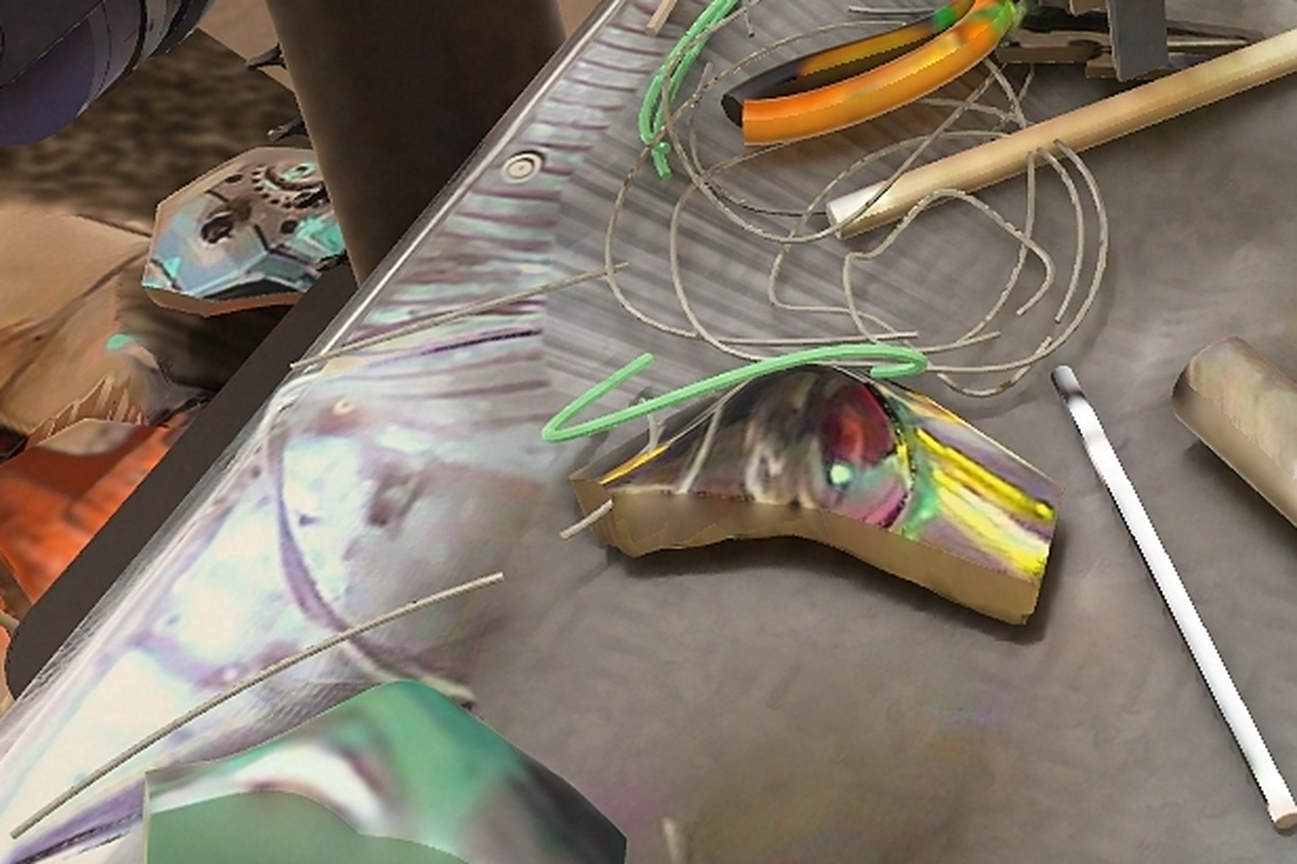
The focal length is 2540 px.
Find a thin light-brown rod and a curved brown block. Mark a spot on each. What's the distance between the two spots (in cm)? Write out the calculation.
Thin light-brown rod: pixel (656, 22), depth ≈ 103.2 cm
Curved brown block: pixel (804, 423), depth ≈ 83.7 cm
Difference in the image plane ≈ 17.2 cm
Depth difference = 103.2 − 83.7 = 19.5 cm
Straight-line distance = √(difference in the image plane² + depth difference²) = √(17.2² + 19.5²) = 26.0 cm
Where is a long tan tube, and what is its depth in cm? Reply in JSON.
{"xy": [1138, 114], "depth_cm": 95.3}
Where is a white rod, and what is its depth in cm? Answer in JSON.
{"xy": [1110, 463], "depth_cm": 84.1}
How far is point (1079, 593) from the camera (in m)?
0.816
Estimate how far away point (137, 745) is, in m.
0.791
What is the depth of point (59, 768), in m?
0.804
